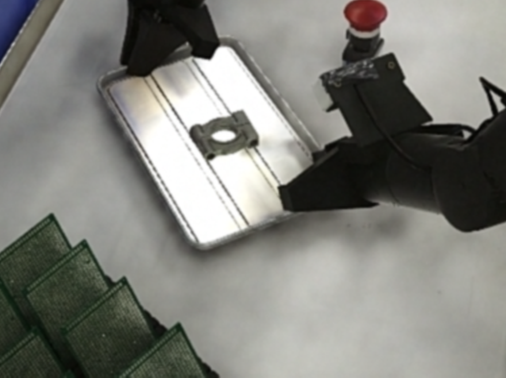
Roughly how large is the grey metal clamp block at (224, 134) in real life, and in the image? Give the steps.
Physical size: about 5.2 cm
Edge pixels: (196, 144), (252, 126)
Size in the image = sqrt((252 - 196)^2 + (144 - 126)^2) = 59 px
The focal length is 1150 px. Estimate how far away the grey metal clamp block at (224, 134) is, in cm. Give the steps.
Distance = focal length * physical size / size in the image = 1150 * 5.2 / 59 = 101.4 cm
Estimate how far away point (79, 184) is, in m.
1.014
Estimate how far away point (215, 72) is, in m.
1.084
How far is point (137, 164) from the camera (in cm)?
102.7
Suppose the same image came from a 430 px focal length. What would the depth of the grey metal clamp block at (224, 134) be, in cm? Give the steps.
Distance = focal length * physical size / size in the image = 430 * 5.2 / 59 = 37.9 cm
